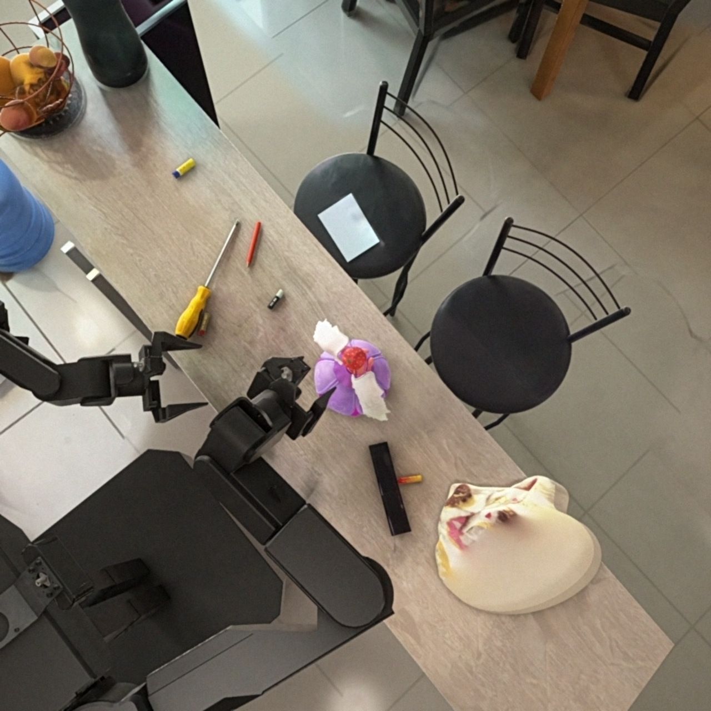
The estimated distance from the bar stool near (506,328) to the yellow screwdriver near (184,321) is 0.77 m.
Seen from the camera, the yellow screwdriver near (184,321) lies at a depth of 1.33 m.
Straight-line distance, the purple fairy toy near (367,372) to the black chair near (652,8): 1.90 m.
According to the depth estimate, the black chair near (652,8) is 2.33 m from the camera.
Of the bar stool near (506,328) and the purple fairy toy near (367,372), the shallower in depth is the purple fairy toy.
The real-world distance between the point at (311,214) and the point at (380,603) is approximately 1.07 m.
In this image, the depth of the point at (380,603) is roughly 0.91 m.
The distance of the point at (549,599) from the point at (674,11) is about 1.98 m.
